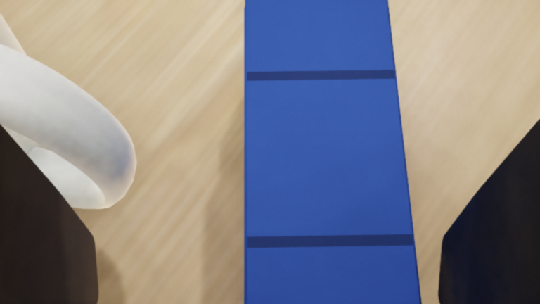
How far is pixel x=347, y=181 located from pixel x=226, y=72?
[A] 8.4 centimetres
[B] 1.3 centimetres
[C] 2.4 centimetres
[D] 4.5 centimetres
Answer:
[A] 8.4 centimetres
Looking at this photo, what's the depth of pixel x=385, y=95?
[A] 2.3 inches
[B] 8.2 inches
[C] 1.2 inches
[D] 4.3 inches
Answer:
[D] 4.3 inches
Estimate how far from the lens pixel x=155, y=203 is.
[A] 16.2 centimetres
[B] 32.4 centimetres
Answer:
[A] 16.2 centimetres
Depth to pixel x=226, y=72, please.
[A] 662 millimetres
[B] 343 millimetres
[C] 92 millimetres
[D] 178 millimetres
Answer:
[D] 178 millimetres
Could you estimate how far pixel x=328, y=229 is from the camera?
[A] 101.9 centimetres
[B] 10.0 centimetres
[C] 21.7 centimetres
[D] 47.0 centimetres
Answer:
[B] 10.0 centimetres
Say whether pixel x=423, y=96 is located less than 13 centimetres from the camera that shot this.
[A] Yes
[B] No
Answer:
[B] No
